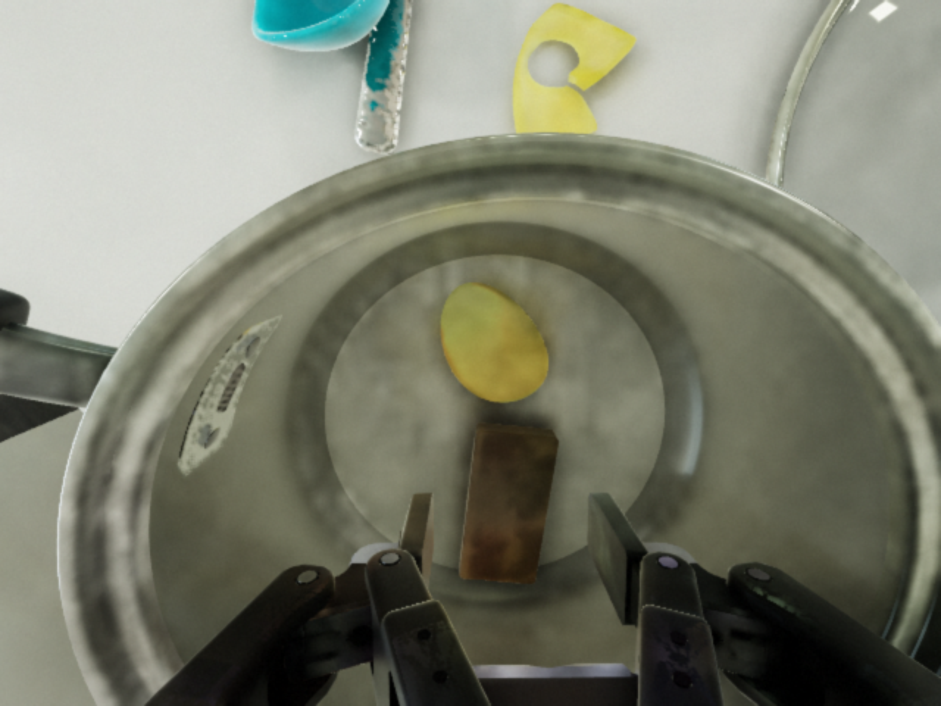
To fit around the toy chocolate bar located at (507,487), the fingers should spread 0.033 m.
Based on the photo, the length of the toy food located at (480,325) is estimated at 0.050 m.
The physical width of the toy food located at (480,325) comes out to 0.034 m.
